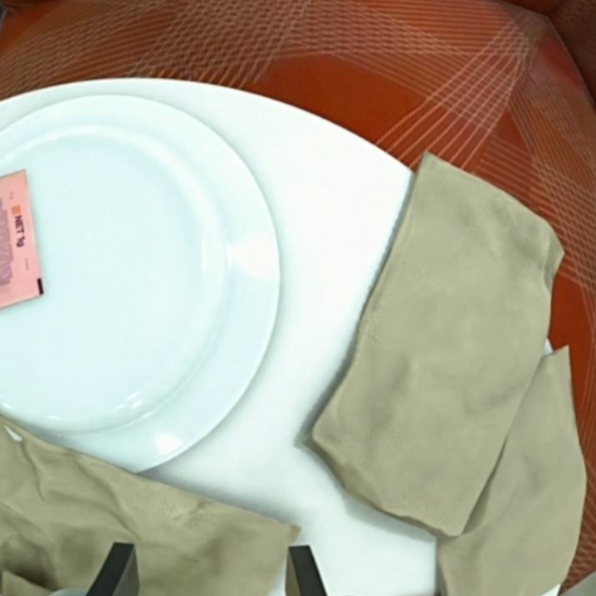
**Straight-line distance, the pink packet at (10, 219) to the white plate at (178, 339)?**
9.4 centimeters.

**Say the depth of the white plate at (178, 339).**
14.9 centimeters.

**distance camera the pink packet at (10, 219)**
13.9 centimeters.

